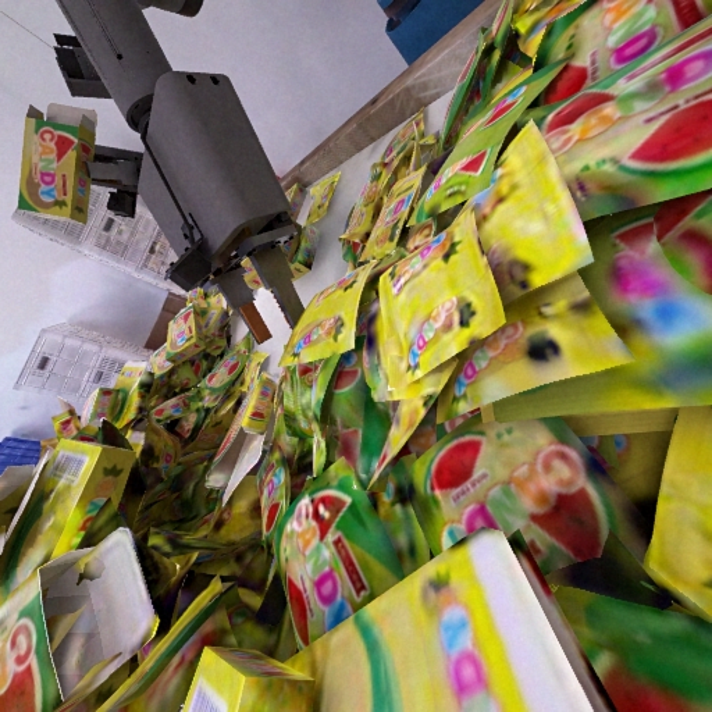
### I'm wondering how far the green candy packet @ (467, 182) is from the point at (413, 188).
6.8 centimeters

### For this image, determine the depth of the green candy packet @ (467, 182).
11.5 centimeters

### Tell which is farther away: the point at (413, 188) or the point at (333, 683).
The point at (413, 188)

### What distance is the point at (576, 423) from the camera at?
9.4 centimeters

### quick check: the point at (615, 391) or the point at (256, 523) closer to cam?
The point at (615, 391)

